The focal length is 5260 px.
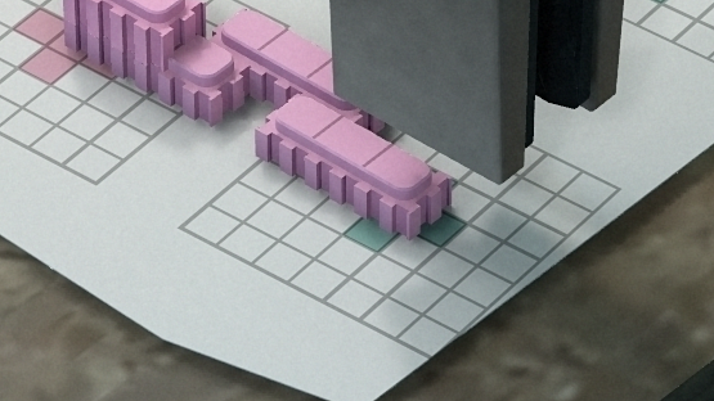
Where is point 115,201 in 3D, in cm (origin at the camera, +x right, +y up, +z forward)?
(-2.6, 0.0, 57.4)

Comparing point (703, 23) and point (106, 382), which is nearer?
point (106, 382)

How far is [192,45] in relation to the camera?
58.5cm

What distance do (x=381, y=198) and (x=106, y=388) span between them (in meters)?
0.038

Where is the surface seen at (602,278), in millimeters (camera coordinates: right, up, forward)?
(27, -8, 567)

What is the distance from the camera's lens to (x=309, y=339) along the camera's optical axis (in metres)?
0.557

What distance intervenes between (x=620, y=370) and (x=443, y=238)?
0.026 m

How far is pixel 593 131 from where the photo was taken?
0.582m

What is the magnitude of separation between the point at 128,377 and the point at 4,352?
0.045 ft

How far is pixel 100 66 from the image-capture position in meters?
0.591

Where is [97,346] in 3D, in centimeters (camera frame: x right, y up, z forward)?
(-2.8, -1.6, 55.9)

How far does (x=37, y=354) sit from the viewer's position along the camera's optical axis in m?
0.558

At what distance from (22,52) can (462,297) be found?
0.209ft

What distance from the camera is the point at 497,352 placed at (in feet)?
1.832

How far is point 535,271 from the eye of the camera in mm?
565

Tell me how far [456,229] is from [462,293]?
10 millimetres

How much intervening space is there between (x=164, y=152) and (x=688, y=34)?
0.062m

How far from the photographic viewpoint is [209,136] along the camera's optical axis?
582 mm

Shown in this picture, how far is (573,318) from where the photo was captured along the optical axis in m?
0.563
